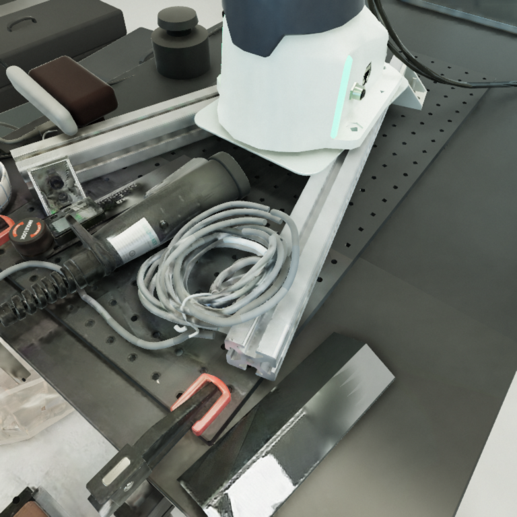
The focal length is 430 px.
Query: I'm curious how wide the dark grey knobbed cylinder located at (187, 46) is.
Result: 0.077 m.
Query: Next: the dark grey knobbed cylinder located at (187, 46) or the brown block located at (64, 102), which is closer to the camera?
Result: The brown block.
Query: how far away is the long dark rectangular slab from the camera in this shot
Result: 0.280 m.
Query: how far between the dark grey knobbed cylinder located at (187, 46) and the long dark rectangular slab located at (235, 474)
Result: 0.532 m.
